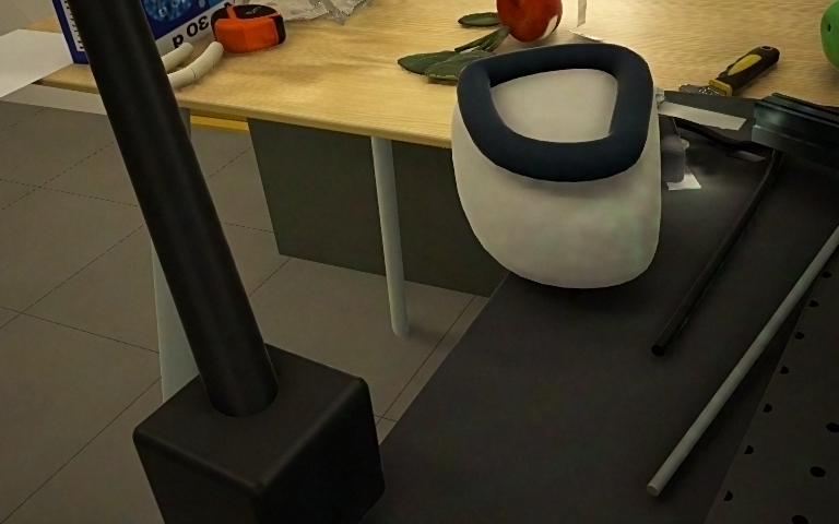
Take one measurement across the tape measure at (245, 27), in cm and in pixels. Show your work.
Physical size: about 8.7 cm
Edges: (213, 33), (283, 21)
Apparent size = sqrt((283 - 213)^2 + (33 - 21)^2) = 71 px
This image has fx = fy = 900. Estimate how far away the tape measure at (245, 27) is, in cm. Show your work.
Depth = focal length * physical size / apparent size = 900 * 8.7 / 71 = 110.3 cm
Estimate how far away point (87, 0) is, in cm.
30.5
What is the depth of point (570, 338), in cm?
42.5
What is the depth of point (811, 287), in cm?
43.7
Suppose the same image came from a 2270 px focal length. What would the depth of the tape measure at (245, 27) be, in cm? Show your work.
Depth = focal length * physical size / apparent size = 2270 * 8.7 / 71 = 278.2 cm
